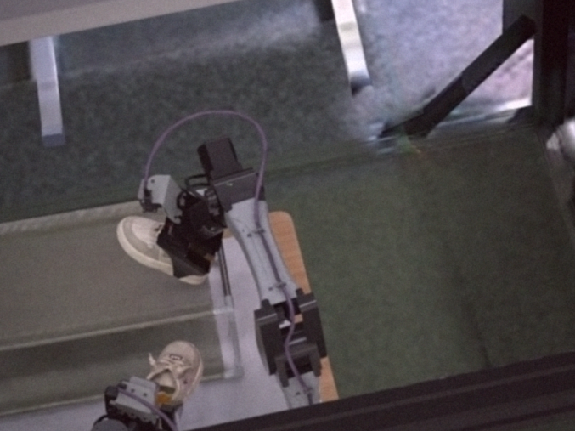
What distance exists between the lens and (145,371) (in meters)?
3.300

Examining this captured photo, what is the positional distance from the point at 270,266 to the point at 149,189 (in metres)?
0.282

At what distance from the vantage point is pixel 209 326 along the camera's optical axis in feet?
10.994

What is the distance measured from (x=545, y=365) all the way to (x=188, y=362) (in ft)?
5.258

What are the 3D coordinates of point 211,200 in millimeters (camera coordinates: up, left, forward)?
(23, 114, 2892)

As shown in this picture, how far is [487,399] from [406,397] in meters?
0.062

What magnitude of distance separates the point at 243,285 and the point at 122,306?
0.315 meters

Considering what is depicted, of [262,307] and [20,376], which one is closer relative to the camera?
[262,307]

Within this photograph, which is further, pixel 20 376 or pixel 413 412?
pixel 20 376

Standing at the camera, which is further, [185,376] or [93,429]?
[185,376]

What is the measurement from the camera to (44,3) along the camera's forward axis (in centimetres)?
185.0

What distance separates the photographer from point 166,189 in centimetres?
299.5

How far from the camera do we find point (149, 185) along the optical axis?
9.855ft

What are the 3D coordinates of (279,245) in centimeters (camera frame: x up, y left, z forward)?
(-5.4, 1.4, 348.1)

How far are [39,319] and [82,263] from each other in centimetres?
13.0

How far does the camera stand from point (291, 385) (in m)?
2.847

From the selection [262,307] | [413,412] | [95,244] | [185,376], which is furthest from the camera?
[95,244]

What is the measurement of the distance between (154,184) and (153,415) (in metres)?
0.368

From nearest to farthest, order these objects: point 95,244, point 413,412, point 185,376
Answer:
1. point 413,412
2. point 185,376
3. point 95,244

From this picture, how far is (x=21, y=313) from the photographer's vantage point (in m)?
3.162

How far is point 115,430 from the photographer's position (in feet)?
9.211

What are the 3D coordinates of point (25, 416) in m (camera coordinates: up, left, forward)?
(-0.338, 0.443, 3.261)

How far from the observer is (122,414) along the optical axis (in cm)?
290.5
